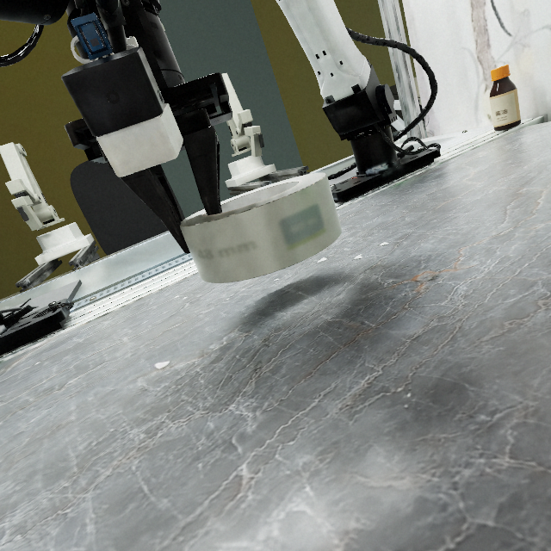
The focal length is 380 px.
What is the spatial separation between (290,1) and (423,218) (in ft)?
1.007

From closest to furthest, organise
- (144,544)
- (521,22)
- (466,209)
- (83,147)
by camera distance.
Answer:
(144,544) < (83,147) < (466,209) < (521,22)

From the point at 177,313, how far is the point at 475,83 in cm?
75.9

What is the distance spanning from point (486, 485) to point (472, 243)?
0.209 metres

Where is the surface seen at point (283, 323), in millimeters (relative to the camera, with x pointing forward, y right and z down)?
(273, 6, 34)

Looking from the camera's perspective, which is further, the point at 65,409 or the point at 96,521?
the point at 65,409

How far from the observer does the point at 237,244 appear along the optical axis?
23.8 centimetres

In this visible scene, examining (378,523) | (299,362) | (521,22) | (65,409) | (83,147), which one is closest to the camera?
(378,523)

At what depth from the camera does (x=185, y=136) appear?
238mm

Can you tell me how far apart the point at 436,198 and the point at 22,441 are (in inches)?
17.51

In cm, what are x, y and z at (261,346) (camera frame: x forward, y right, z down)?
(25.2, -0.9, 4.7)

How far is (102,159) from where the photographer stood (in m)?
0.265

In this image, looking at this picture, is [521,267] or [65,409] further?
[65,409]

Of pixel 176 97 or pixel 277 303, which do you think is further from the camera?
pixel 277 303

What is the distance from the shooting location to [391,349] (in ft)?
0.657

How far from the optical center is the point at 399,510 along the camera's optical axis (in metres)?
0.121

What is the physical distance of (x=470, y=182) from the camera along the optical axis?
17.74 inches

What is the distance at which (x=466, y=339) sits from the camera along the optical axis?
0.611 ft

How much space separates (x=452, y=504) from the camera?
0.384 ft

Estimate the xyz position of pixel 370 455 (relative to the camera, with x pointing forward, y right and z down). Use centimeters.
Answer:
(14.4, 3.6, 6.8)

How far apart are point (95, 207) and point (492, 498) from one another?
81.77 inches

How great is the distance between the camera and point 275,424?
178mm

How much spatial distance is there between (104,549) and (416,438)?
0.418 feet
